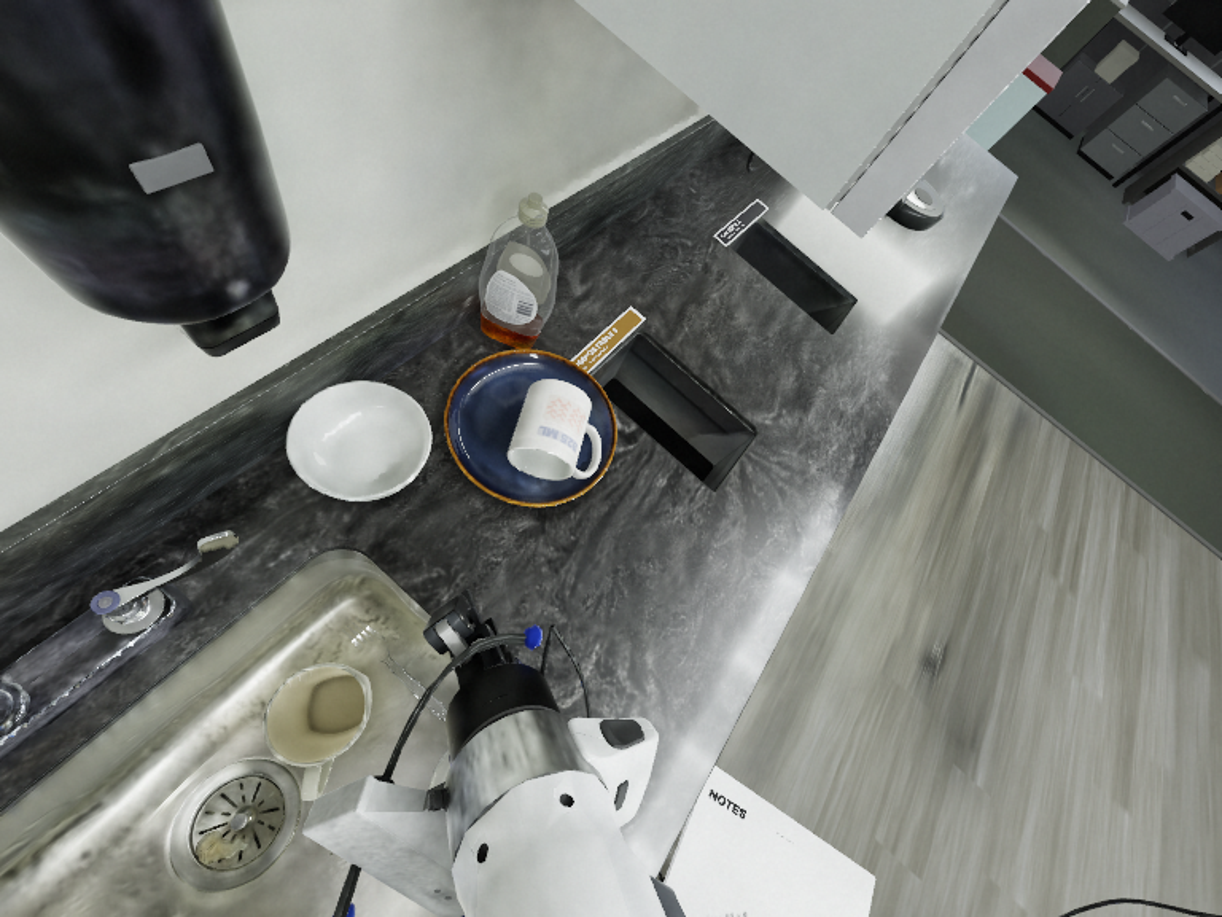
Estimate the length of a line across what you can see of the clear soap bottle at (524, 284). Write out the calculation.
True size ≈ 9.2 cm
Opposite edges: (480, 271), (555, 293)
Apparent size = √((555 − 480)² + (293 − 271)²) = 78 px
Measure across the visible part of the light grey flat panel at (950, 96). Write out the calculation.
True size ≈ 1.9 cm
Opposite edges: (937, 84), (974, 120)
Apparent size = √((974 − 937)² + (120 − 84)²) = 52 px
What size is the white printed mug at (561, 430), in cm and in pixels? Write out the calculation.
True size ≈ 12.1 cm
Opposite edges: (546, 479), (576, 387)
Apparent size = √((576 − 546)² + (479 − 387)²) = 97 px
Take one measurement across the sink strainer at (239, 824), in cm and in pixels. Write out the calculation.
True size ≈ 8.3 cm
Opposite edges: (210, 796), (264, 849)
Apparent size = √((264 − 210)² + (849 − 796)²) = 76 px
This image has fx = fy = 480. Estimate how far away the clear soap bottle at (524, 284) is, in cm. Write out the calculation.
Depth = focal length × true size / apparent size = 480 × 9.2 / 78 = 56.6 cm
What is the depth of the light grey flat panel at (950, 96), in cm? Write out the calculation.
Depth = focal length × true size / apparent size = 480 × 1.9 / 52 = 17.5 cm
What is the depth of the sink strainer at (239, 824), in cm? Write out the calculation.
Depth = focal length × true size / apparent size = 480 × 8.3 / 76 = 52.4 cm
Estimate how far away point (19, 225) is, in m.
0.18
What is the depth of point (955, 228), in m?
1.23
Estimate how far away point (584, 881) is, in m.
0.20
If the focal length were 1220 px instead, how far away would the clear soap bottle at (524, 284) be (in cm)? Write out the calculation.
Depth = focal length × true size / apparent size = 1220 × 9.2 / 78 = 143.9 cm
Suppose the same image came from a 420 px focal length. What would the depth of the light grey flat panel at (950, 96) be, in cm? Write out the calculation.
Depth = focal length × true size / apparent size = 420 × 1.9 / 52 = 15.3 cm
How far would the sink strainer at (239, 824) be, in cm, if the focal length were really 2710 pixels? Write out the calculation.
Depth = focal length × true size / apparent size = 2710 × 8.3 / 76 = 296.0 cm
